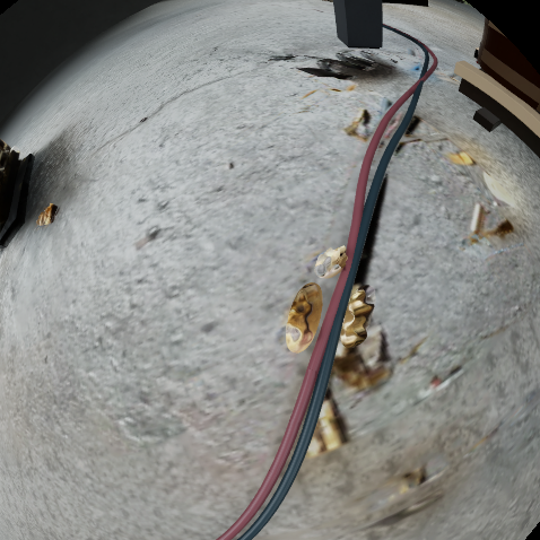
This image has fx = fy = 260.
distance from camera to the oval golden brown scrap located at (307, 314)?
A. 409mm B. 144mm C. 204mm D. 289mm
D
What is the distance between the camera and the surface at (357, 311)?
A. 540mm B. 152mm C. 286mm
C
distance from camera to the surface at (20, 191)?
A. 583mm B. 833mm
A
From the camera's point of view, is the surface at (354, 299) more than 190mm away?
A. No B. Yes
B
